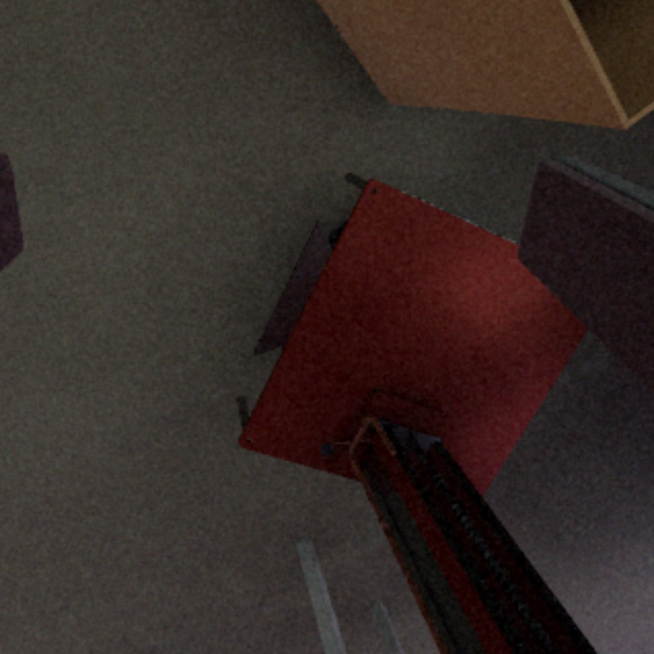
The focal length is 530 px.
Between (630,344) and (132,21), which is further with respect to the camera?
(132,21)

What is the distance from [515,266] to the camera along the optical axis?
1.04 m

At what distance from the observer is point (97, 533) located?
1.37 metres

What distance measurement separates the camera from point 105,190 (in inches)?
39.08

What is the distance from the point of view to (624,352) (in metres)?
0.08

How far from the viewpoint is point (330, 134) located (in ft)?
3.52

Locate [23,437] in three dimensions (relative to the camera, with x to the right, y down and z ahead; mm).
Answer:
(-712, 242, 1190)

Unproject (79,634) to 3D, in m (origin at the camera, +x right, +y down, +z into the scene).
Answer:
(-0.683, 0.795, 1.494)

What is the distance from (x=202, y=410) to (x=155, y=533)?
376 mm

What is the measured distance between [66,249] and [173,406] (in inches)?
17.73

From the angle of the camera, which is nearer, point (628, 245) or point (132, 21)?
point (628, 245)

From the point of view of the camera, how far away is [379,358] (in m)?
1.05

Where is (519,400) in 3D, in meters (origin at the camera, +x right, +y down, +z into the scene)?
(0.373, 0.126, 1.186)

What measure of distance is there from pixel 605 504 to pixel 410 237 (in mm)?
1269

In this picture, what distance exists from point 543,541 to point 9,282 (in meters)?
1.66

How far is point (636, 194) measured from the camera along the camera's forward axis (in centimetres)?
7.9

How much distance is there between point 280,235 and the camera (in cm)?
114.5

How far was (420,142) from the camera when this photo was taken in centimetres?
114.0

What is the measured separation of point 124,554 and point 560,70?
56.41 inches

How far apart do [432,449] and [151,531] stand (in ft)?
2.56
